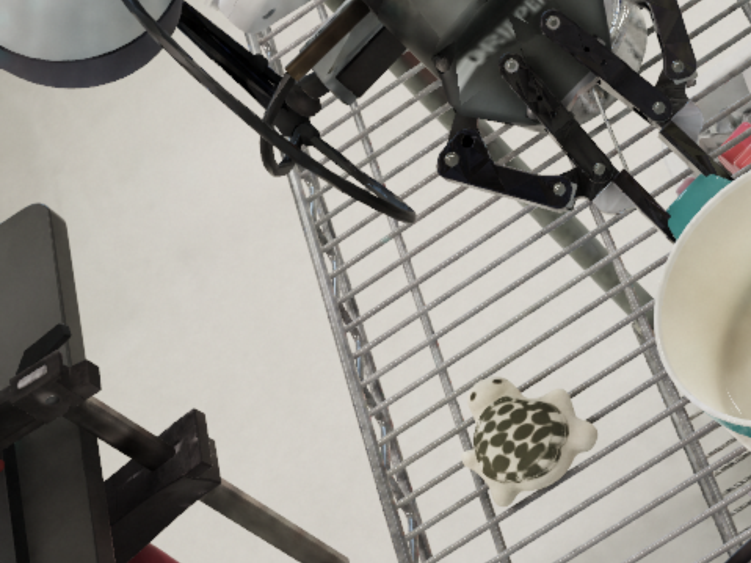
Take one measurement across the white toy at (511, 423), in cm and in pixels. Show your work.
Actual span ≈ 6.0 cm
Endpoints: (478, 382), (557, 479)
Span in the image = √((557 - 478)² + (479 - 382)²) = 125 px
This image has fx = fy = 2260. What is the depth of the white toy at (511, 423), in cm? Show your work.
Distance = focal length · actual span / span in the image = 2260 · 6.0 / 125 = 108.5 cm
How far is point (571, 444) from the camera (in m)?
1.032
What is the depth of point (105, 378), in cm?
235.5
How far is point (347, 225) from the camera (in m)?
2.295
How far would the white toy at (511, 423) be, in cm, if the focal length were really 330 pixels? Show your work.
Distance = focal length · actual span / span in the image = 330 · 6.0 / 125 = 15.8 cm
